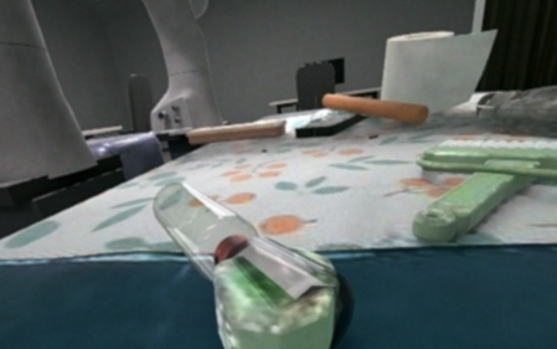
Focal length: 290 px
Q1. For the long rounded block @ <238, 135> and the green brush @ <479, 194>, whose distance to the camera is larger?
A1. The long rounded block.

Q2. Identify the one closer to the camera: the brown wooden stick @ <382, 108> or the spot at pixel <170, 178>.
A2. The spot at pixel <170, 178>.

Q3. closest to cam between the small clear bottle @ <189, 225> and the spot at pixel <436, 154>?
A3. The small clear bottle @ <189, 225>.

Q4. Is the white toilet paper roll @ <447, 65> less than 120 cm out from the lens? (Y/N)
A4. Y.

